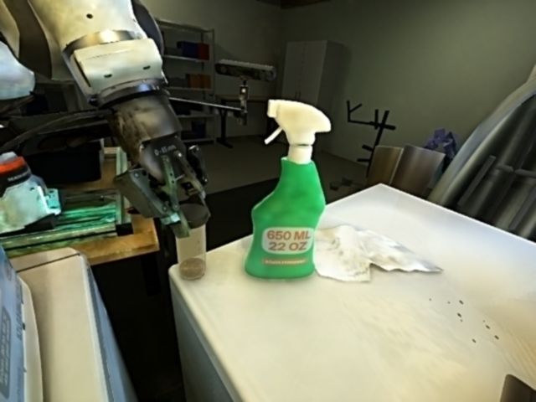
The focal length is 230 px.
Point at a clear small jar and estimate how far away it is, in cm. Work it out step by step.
Position in the image: (187, 262)
Opposite edges: (177, 253), (205, 251)
Apparent size = √((205 − 177)² + (253 − 251)²) = 28 px
True size ≈ 3.9 cm
Distance = focal length × true size ÷ apparent size = 230 × 3.9 ÷ 28 = 32.0 cm
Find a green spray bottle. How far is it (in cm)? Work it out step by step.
Position in the image: (286, 245)
Opposite edges: (251, 214), (318, 224)
Apparent size = √((318 − 251)² + (224 − 214)²) = 68 px
True size ≈ 10.1 cm
Distance = focal length × true size ÷ apparent size = 230 × 10.1 ÷ 68 = 34.2 cm
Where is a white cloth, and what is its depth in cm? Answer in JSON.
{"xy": [332, 249], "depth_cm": 45.2}
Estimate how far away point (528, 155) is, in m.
0.775
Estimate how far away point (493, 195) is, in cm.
86.5
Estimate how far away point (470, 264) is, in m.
0.466
